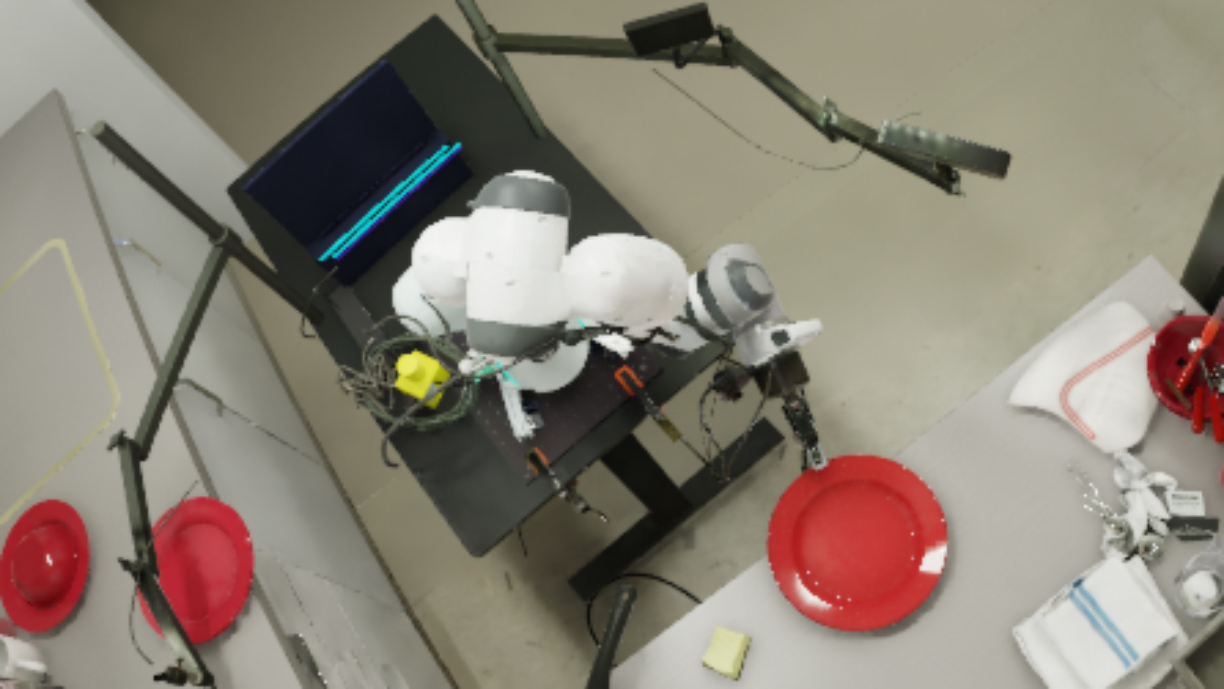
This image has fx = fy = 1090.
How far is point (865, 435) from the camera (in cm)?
258.1
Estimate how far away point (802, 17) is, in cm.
300.6
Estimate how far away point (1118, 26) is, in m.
2.846
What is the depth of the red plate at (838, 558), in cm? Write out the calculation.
Actual span ≈ 25.8 cm
Edge pixels: (765, 543), (946, 543)
Span in pixels = 946 - 765 = 181 px
Depth = focal length · actual span / span in pixels = 1090 · 25.8 / 181 = 155.4 cm
